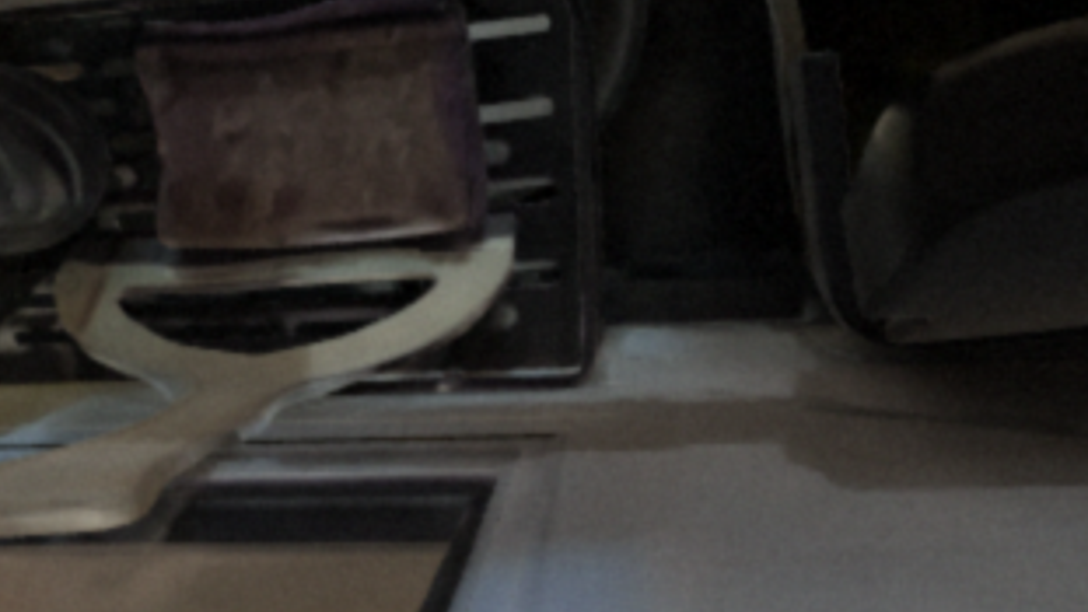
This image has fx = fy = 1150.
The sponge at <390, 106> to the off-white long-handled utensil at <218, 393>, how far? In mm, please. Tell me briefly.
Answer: Roughly 108 mm in a straight line.
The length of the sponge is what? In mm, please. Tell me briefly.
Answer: I make the sponge about 110 mm.
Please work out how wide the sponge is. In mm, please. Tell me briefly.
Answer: About 77 mm.
